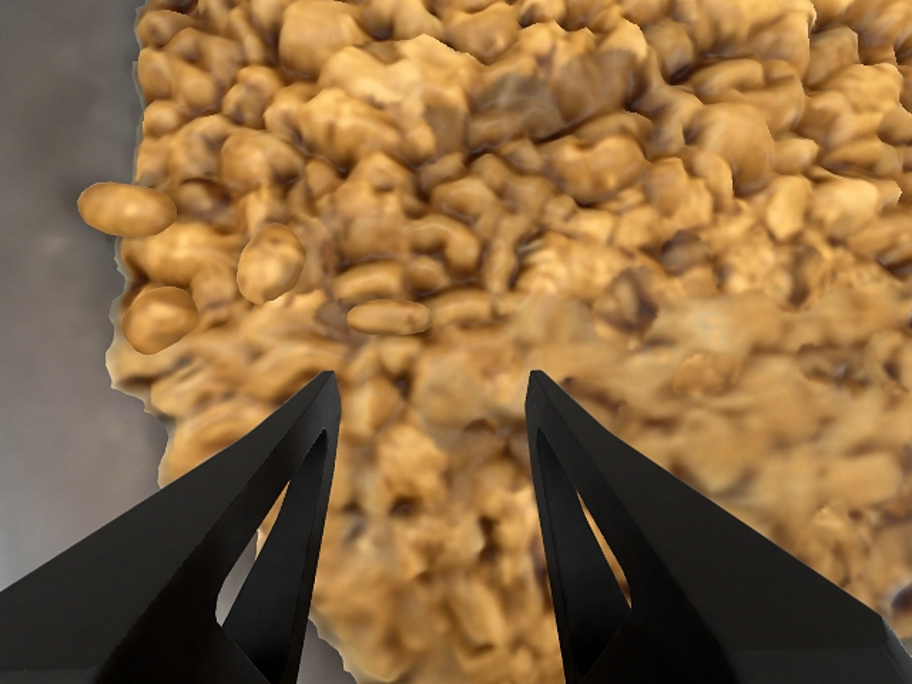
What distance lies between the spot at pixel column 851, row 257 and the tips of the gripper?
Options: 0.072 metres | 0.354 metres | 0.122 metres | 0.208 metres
0.208 metres

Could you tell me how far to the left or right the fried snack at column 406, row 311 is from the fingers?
0.012 metres left.

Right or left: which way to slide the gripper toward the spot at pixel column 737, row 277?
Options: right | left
right

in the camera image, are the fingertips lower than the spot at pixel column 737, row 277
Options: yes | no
yes

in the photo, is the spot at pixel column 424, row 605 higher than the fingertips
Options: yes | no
no

